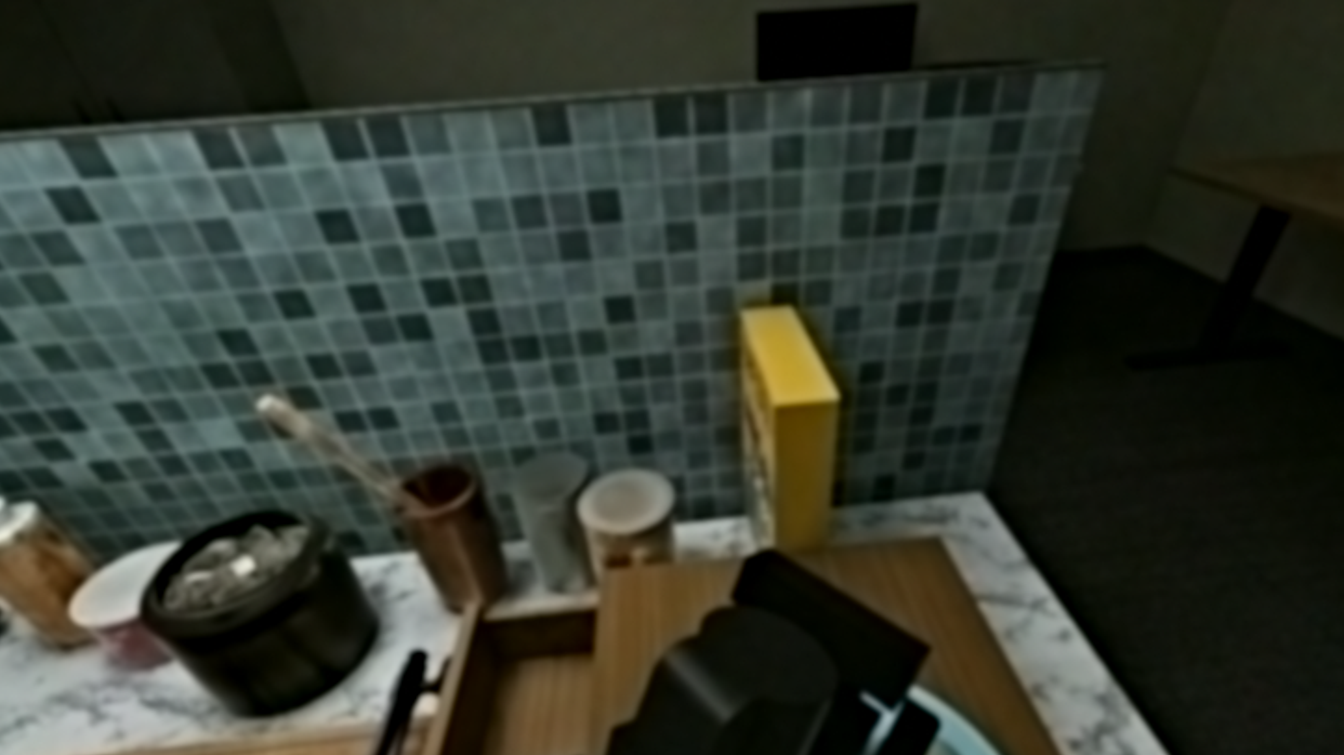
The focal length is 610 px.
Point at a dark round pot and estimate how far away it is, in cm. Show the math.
Position in the image: (296, 644)
Edges: (207, 528), (312, 702)
Apparent size = √((312 - 207)² + (702 - 528)²) = 203 px
True size ≈ 21.0 cm
Distance from the camera = focal length · true size / apparent size = 610 · 21.0 / 203 = 63.1 cm
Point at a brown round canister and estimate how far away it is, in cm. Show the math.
Position in the image: (469, 543)
Edges: (423, 467), (493, 606)
Apparent size = √((493 - 423)² + (606 - 467)²) = 156 px
True size ≈ 17.7 cm
Distance from the camera = focal length · true size / apparent size = 610 · 17.7 / 156 = 69.2 cm
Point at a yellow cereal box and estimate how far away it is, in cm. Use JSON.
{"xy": [779, 378], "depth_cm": 53.6}
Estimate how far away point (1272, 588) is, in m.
1.525
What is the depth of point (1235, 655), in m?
1.382
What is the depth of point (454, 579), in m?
0.662
